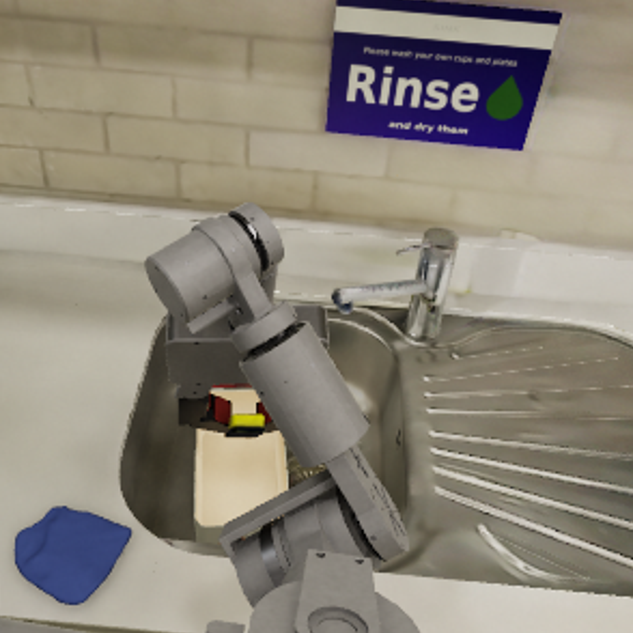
What is the true 3D distance from the surface at [158, 509] to the blue cloth at [89, 547]? (Unit: cm) 24.4 centimeters.
How far back from the lens is the chrome tap spout at [377, 291]? (Unit: cm) 103.1 centimeters.
Depth check: which is nearer the camera, the blue cloth at [89, 547] or the surface at [352, 470]? The surface at [352, 470].
What depth would a depth sensor at the camera report for the surface at [457, 369]? (Unit: cm) 114.6 centimeters.
Tell me the distance from the camera to the surface at [158, 509]. (Unit: cm) 110.4 centimeters.
Measure how far the surface at [457, 369] and the chrome tap spout at [377, 291] are from each other. (Unit: cm) 20.3 centimeters.
Which is at a greater distance from the camera, the surface at [397, 291] or the surface at [177, 324]? The surface at [397, 291].
